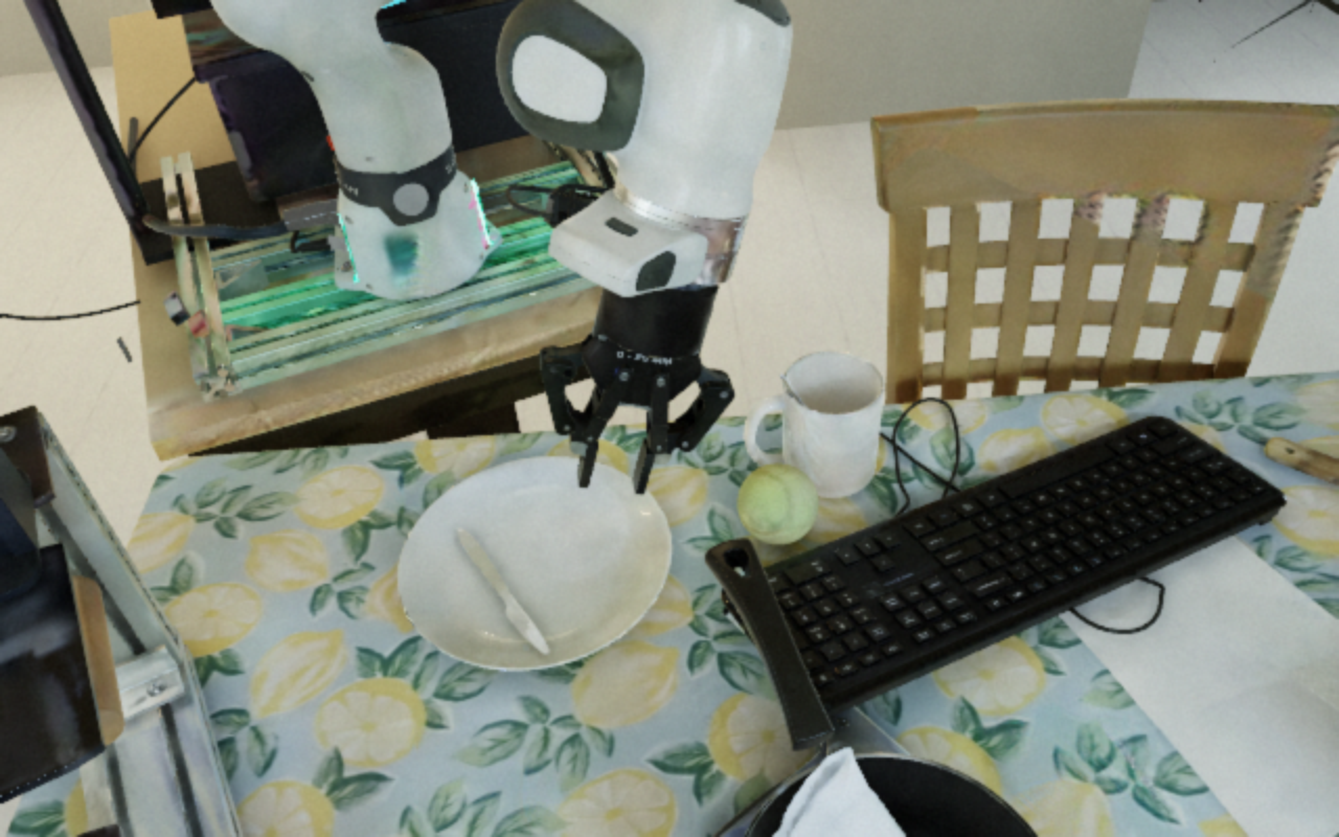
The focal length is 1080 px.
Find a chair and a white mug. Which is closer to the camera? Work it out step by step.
Chair: pixel (1247, 164), depth ~ 100.3 cm
White mug: pixel (852, 415), depth ~ 85.6 cm
Depths: 85.6 < 100.3
Closer to the camera: white mug
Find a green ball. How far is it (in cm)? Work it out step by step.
Location: (775, 488)
Endpoints: (736, 503), (818, 503)
Span in the image = 818 - 736 = 82 px
True span ~ 6.5 cm
Depth = focal length * true span / span in the image = 1080 * 6.5 / 82 = 85.6 cm
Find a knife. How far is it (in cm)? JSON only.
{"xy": [469, 543], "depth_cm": 88.2}
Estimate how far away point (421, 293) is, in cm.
113.7
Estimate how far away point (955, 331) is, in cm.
110.7
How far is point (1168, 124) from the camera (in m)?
1.006
